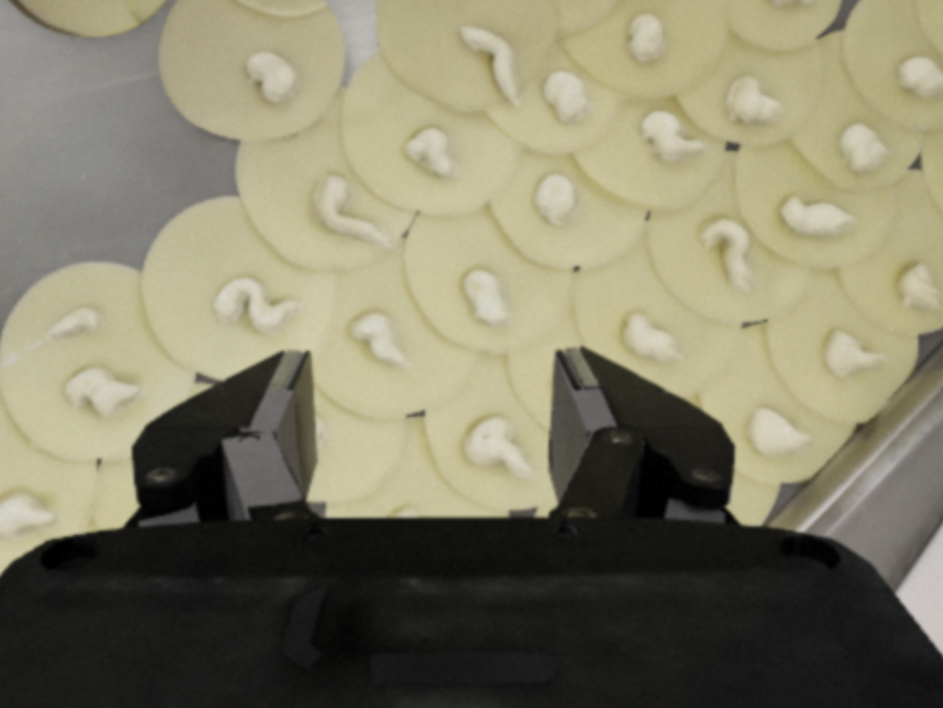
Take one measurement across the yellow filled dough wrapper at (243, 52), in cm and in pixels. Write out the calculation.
Actual size ≈ 8.6 cm
Opposite edges: (158, 52), (344, 52)
Apparent size = 344 - 158 = 186 px
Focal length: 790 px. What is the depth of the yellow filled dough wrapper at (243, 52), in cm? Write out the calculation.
Depth = focal length · actual size / apparent size = 790 · 8.6 / 186 = 36.5 cm
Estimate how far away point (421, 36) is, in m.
0.38
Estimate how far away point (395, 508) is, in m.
0.37
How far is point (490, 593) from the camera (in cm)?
6.9
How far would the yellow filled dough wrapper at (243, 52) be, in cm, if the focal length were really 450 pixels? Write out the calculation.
Depth = focal length · actual size / apparent size = 450 · 8.6 / 186 = 20.8 cm
